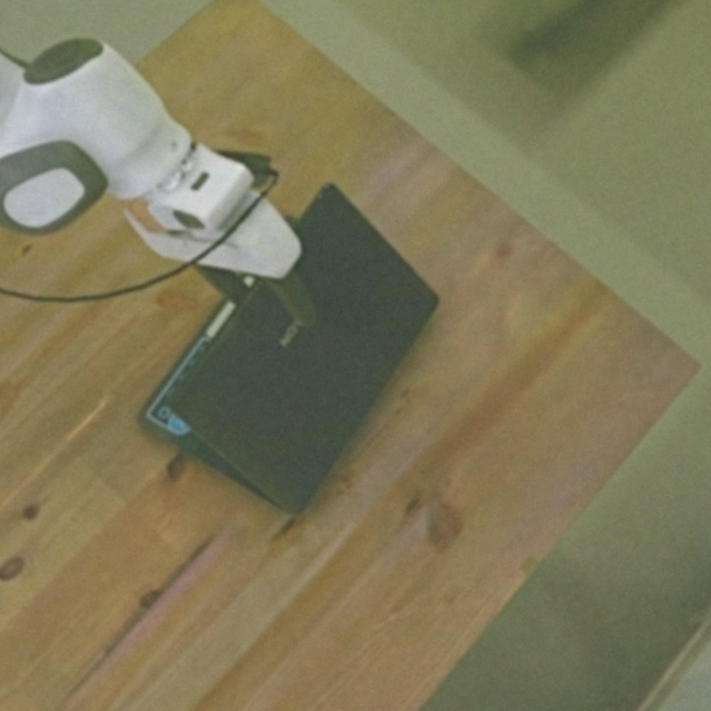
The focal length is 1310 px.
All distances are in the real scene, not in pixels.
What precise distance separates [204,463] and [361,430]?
172 millimetres

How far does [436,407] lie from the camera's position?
1.46 meters

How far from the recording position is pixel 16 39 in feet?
7.93

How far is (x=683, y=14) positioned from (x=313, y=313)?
156.5cm

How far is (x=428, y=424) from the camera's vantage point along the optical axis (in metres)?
1.45

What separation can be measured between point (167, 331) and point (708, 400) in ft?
3.80

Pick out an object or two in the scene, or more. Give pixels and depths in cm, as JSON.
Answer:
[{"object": "black laptop", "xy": [290, 384], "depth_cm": 135.5}]

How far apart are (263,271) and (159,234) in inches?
5.47

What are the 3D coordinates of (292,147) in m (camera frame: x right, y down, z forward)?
(-0.074, -0.246, 1.553)

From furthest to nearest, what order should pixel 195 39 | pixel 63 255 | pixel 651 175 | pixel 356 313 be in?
pixel 651 175, pixel 195 39, pixel 63 255, pixel 356 313

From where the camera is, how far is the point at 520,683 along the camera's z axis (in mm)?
2093

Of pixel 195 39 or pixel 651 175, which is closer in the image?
pixel 195 39

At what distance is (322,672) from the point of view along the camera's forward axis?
1356 millimetres

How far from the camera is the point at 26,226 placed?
3.794ft

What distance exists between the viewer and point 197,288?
148.5 centimetres

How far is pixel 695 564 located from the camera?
217.4cm

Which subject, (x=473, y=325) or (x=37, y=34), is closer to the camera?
(x=473, y=325)

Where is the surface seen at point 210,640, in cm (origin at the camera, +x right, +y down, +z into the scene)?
(-14.6, 28.8, 135.9)
